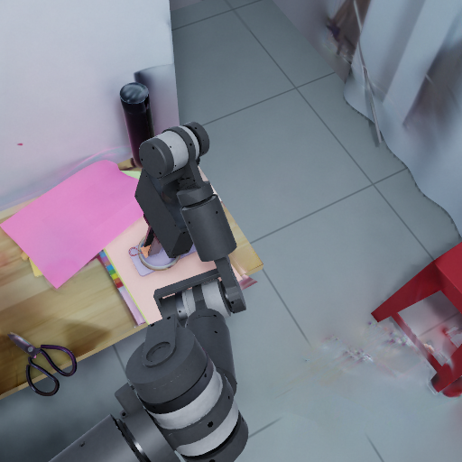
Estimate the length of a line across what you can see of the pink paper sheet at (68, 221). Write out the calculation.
Actual size ~ 28.1 cm
Edge pixels: (28, 256), (125, 173)
Apparent size = sqrt((125 - 28)**2 + (256 - 173)**2) = 128 px
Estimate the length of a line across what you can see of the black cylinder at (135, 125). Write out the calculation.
Actual size ~ 5.8 cm
Edge pixels: (126, 127), (153, 122)
Apparent size = sqrt((153 - 126)**2 + (127 - 122)**2) = 27 px
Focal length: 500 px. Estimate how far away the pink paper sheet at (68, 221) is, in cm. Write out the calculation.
Distance = focal length * actual size / apparent size = 500 * 28.1 / 128 = 109.8 cm
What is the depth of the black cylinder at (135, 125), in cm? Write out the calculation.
Distance = focal length * actual size / apparent size = 500 * 5.8 / 27 = 107.4 cm
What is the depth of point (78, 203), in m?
1.132
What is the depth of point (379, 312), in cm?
176.4
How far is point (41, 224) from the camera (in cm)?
110.8
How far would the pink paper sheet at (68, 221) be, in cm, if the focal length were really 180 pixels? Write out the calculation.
Distance = focal length * actual size / apparent size = 180 * 28.1 / 128 = 39.5 cm
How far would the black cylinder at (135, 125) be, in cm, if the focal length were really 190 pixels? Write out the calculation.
Distance = focal length * actual size / apparent size = 190 * 5.8 / 27 = 40.8 cm
